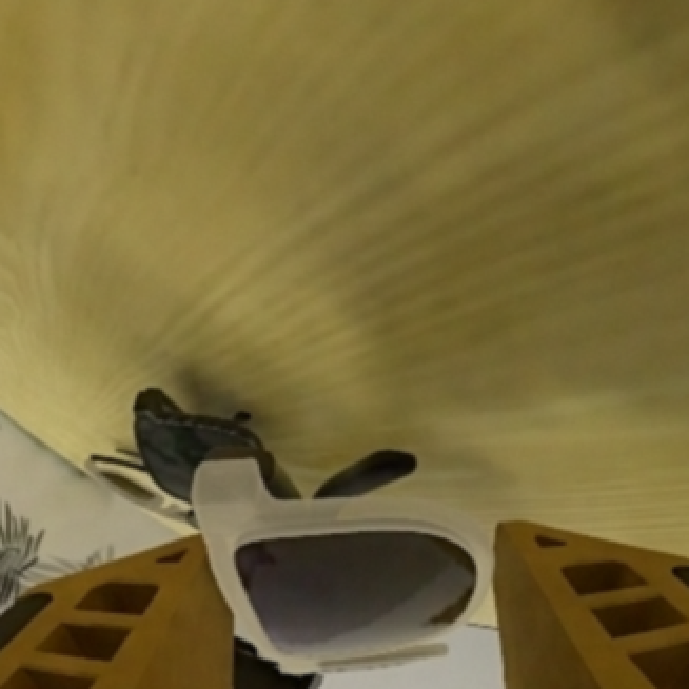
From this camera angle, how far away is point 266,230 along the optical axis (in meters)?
0.124

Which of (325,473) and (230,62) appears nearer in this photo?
(230,62)

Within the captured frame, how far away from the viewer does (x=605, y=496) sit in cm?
15.3

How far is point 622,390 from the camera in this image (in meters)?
0.113

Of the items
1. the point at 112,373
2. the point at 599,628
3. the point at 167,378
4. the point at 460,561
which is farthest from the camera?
the point at 112,373

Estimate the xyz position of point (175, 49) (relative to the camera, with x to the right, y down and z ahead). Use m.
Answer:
(-0.033, -0.057, 0.092)

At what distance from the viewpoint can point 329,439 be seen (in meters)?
0.205

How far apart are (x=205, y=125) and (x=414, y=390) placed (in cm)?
9.0

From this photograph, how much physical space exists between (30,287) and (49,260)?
43mm

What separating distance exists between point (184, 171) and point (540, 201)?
0.079 meters

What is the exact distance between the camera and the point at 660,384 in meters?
0.106

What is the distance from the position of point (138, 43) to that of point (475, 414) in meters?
0.125

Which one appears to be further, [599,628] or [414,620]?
[414,620]

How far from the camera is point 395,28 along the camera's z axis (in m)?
0.073

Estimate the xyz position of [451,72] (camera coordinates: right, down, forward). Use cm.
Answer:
(1.6, -4.2, 7.5)

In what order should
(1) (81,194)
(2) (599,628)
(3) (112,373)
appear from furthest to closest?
(3) (112,373)
(1) (81,194)
(2) (599,628)

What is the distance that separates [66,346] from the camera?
26.0 cm

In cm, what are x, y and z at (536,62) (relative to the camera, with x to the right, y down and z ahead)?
(2.7, -4.1, 6.8)

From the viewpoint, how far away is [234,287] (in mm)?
149

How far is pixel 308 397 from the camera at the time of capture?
7.23 inches

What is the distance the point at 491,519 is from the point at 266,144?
0.167 metres

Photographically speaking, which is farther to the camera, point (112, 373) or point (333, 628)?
point (112, 373)

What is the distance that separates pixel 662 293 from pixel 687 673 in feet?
0.219
